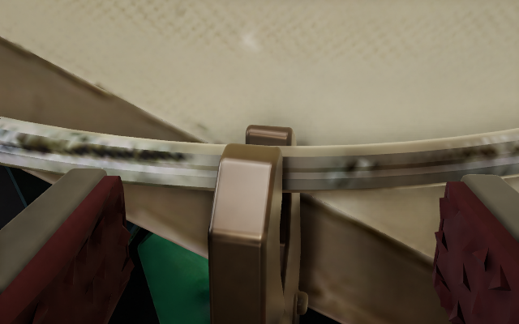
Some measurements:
Operator: Determine if the end effector, advanced 0.03 meters along its pointing direction, would still be short of pixel <302, 158>.
(a) No
(b) Yes
Robot: a
Operator: What depth would a depth sensor at the camera report for pixel <287, 200>?
(a) 0.151 meters
(b) 0.067 meters
(c) 0.101 meters
(d) 0.228 meters
Robot: c
Operator: Pixel <403, 298> — how far ahead of the fingertips along the approach axis?
(a) 0.046 meters
(b) 0.083 meters
Robot: a
Operator: Please report the up or down distance, in the wrist camera image, between the gripper's pointing line and pixel <302, 158>.
Robot: 0.004 meters up
Operator: How much should the claw move across and up or down to aim at pixel <403, 298>?
(a) 0.032 meters left, 0.044 meters up
(b) 0.032 meters left, 0.044 meters down
(c) 0.032 meters right, 0.044 meters up
(d) 0.032 meters right, 0.044 meters down
Robot: d
